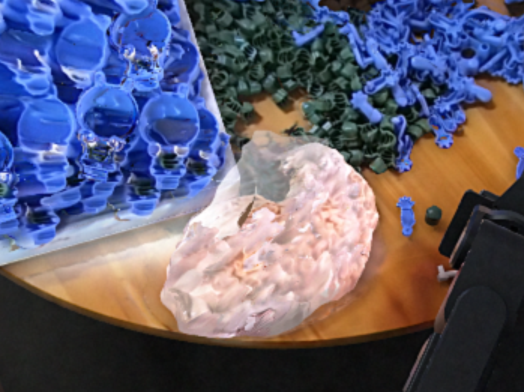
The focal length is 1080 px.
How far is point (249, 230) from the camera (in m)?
1.077
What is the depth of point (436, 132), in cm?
117.9
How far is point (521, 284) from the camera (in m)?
0.881
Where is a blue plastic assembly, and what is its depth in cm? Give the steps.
Location: (99, 162)
Edge pixels: (107, 82), (107, 176)
Apparent span = 176 − 82 = 94 px
Actual span ≈ 9.5 cm
Distance from the camera = focal length × actual span ÷ apparent span = 1080 × 9.5 ÷ 94 = 109.1 cm
